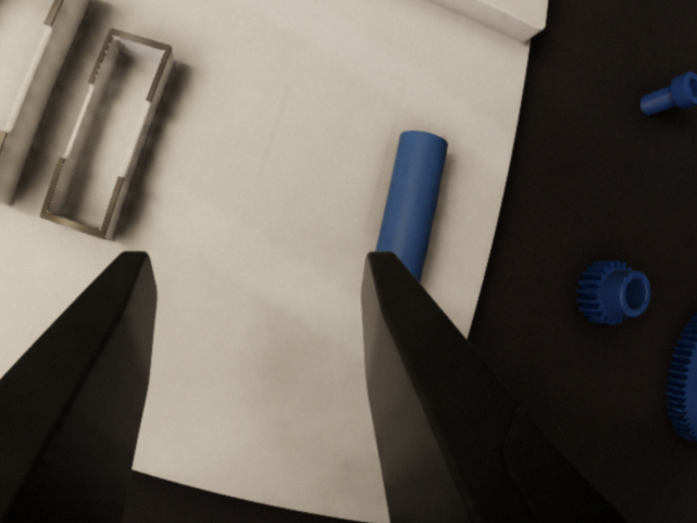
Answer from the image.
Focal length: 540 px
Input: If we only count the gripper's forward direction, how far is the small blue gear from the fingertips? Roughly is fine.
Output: Around 4 centimetres
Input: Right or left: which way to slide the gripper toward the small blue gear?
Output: Right
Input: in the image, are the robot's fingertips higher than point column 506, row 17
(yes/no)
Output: No
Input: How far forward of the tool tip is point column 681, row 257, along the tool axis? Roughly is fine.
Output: Around 7 centimetres
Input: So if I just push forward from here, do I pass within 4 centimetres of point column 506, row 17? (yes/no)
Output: No
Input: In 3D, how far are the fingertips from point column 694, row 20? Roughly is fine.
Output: Around 25 centimetres
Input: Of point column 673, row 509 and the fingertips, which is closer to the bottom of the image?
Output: Point column 673, row 509
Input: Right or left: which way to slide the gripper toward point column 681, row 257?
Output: Right
